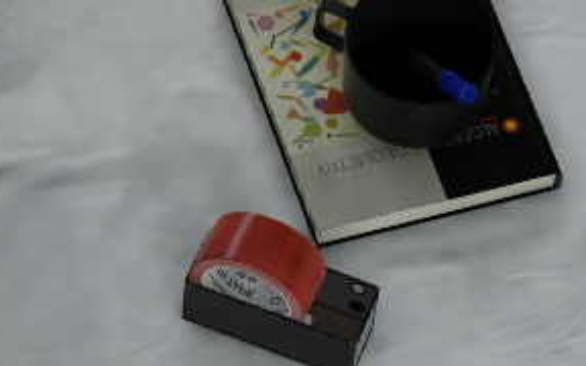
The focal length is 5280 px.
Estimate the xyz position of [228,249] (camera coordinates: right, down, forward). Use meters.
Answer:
(-0.051, 0.053, 4.206)

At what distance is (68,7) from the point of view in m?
4.446

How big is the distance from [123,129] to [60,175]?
68mm

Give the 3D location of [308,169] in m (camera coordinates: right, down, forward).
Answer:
(0.013, -0.011, 4.340)

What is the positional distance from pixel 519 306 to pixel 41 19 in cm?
47.8

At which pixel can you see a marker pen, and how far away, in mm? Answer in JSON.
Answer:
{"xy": [426, 68], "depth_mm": 4314}

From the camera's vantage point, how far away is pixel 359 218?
4.319 m

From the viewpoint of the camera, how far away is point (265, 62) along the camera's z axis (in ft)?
14.409

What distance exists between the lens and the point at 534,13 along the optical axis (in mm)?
4466

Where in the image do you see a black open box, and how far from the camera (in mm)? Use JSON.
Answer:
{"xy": [320, 342], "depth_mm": 4244}

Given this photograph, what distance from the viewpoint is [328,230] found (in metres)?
4.324

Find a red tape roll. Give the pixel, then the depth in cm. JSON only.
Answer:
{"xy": [277, 265], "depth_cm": 420.0}

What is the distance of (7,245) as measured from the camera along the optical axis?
4322 millimetres

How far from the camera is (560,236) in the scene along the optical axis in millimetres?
4356

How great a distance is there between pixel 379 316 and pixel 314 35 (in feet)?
0.800

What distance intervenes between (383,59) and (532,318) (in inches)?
10.14

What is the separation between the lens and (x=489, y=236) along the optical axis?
4.354 metres
